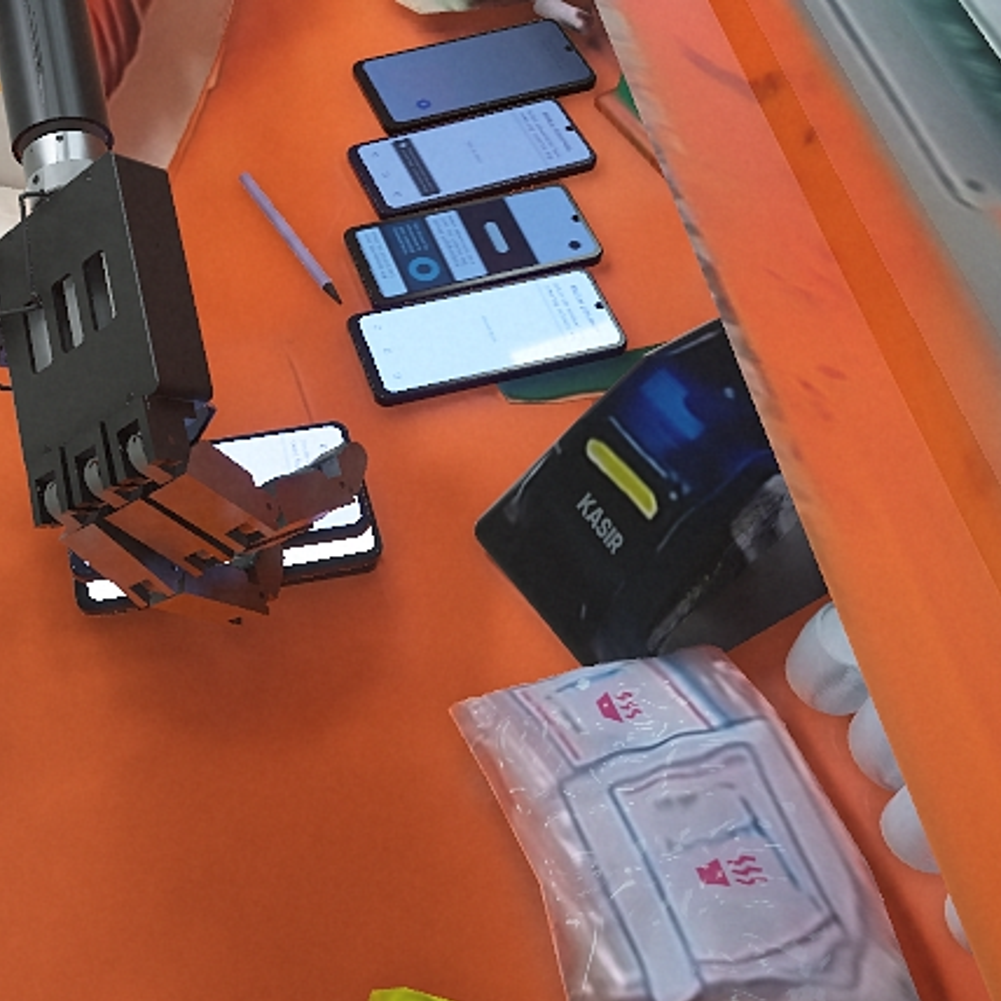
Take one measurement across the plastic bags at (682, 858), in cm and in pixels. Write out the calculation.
True size: about 15.0 cm
Edges: (547, 913), (829, 799)
Size in pixels = sqrt((829 - 547)^2 + (913 - 799)^2) = 304 px
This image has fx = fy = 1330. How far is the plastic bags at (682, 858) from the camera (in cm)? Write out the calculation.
Depth = focal length * true size / size in pixels = 1330 * 15.0 / 304 = 65.6 cm
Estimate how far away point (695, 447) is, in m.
0.684
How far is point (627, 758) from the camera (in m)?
0.637
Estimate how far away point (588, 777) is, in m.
0.636
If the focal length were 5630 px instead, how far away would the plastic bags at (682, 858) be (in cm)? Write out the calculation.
Depth = focal length * true size / size in pixels = 5630 * 15.0 / 304 = 277.8 cm
